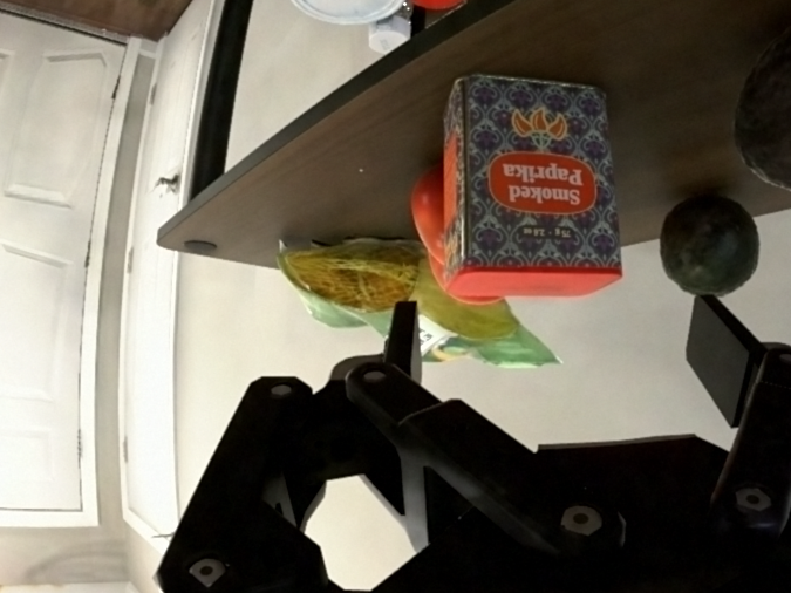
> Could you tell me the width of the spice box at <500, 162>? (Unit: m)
Looks like 0.067 m.
